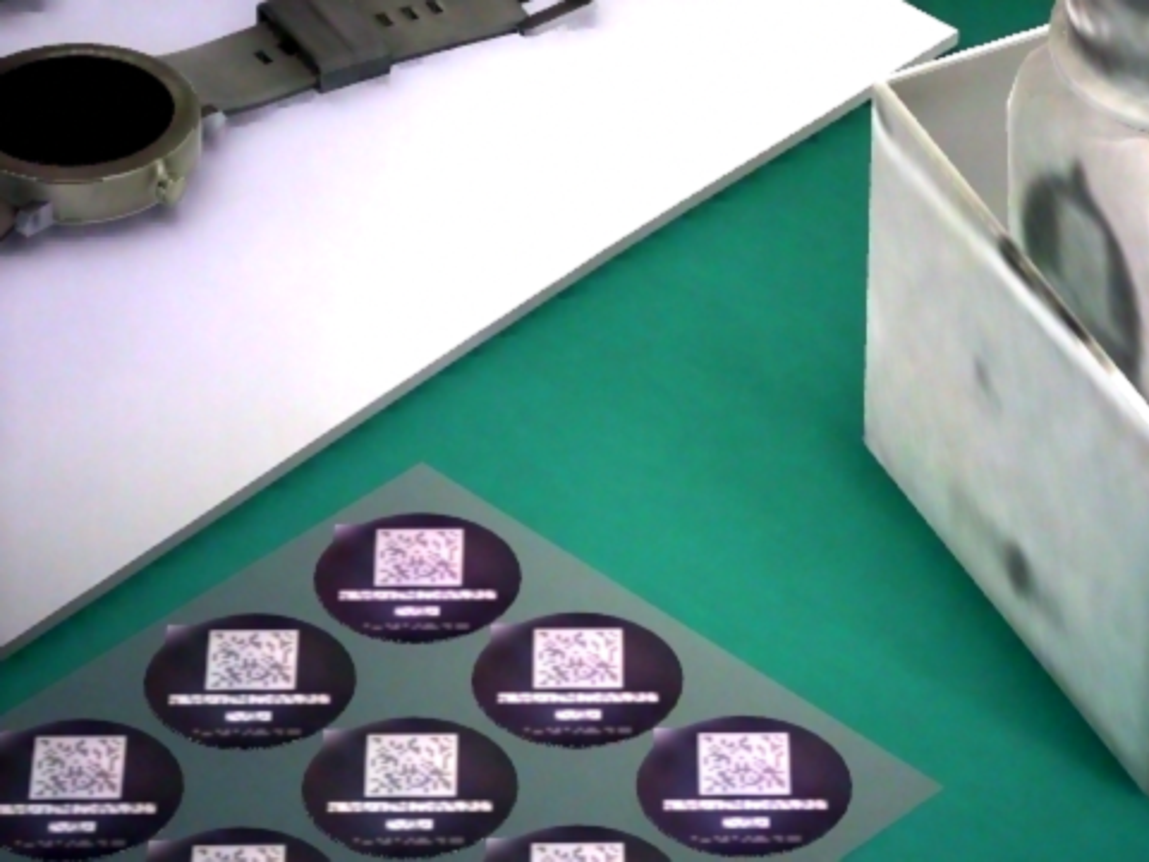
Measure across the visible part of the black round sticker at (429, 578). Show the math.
Real size ≈ 3.5 cm
Edge pixels: (314, 578), (521, 578)
Size in pixels = 521 − 314 = 207 px
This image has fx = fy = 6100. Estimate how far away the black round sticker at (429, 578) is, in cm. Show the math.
Depth = focal length × real size ÷ size in pixels = 6100 × 3.5 ÷ 207 = 103.1 cm
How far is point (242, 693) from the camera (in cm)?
101.7
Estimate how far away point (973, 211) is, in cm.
100.6
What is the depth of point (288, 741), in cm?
100.7
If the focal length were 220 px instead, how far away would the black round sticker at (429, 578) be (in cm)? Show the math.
Depth = focal length × real size ÷ size in pixels = 220 × 3.5 ÷ 207 = 3.7 cm
